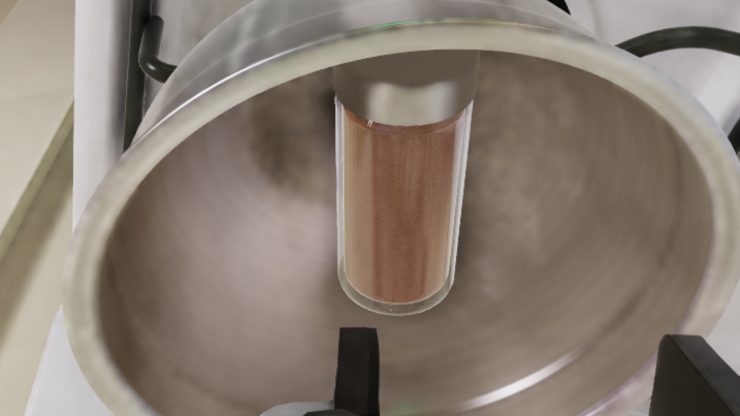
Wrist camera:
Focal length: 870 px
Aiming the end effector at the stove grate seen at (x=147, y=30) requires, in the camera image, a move up.
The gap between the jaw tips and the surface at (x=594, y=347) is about 12 cm.
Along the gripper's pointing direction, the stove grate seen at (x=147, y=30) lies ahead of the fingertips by 16 cm.
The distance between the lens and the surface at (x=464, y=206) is 32 cm.
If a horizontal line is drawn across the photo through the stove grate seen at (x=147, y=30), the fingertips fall below it.
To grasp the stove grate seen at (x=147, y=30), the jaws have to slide left.
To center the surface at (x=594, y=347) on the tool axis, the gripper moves 5 cm right and 4 cm down.
